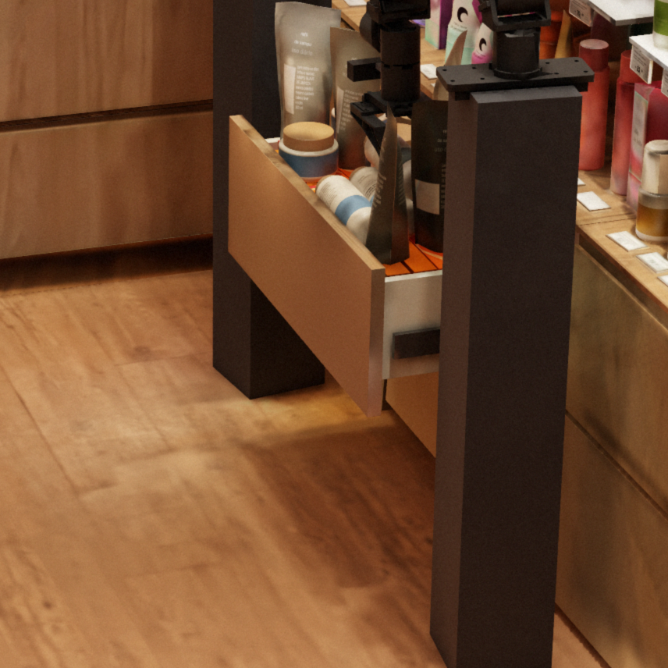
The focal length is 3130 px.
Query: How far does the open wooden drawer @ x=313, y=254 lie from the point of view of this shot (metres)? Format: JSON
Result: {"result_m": 4.52}
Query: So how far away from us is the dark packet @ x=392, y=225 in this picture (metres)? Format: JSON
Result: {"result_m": 4.37}
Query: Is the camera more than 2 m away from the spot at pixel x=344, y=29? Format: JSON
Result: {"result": true}
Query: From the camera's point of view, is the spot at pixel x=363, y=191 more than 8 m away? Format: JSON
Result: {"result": false}
